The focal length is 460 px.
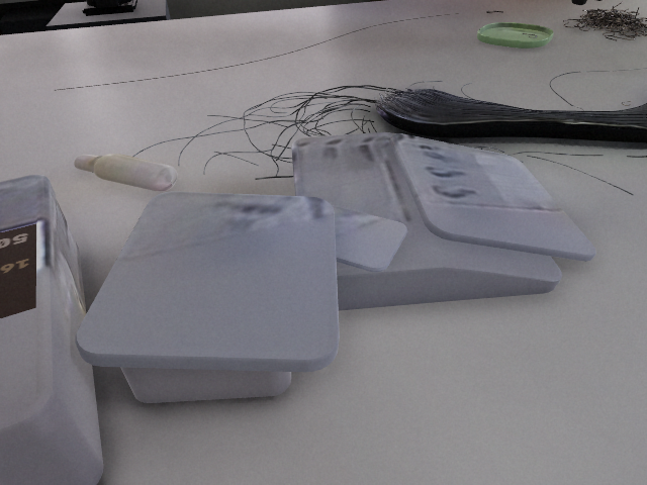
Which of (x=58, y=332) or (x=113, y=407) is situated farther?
(x=113, y=407)

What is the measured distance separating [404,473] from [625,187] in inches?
7.60

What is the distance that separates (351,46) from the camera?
1.450 feet

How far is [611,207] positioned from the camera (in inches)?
8.66

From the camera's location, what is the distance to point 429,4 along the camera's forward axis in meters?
0.578

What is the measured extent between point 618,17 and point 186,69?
1.405ft

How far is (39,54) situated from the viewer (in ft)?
1.487

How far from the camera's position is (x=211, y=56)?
16.99 inches

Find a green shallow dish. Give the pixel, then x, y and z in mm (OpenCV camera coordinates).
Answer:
(510, 34), at (183, -203, 450)

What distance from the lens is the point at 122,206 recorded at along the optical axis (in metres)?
0.233

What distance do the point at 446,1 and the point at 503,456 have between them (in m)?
0.600

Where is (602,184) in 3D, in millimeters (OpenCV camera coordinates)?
(143, -30, 236)

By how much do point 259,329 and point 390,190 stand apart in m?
0.101

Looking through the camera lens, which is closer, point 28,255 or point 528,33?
point 28,255

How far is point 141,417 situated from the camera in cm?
14.0

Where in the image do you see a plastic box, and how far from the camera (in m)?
(190,287), 0.137 m

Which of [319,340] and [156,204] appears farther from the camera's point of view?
[156,204]

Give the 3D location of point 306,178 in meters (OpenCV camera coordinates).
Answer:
(-0.008, -0.030, 0.212)

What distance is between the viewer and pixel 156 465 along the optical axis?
12.8cm
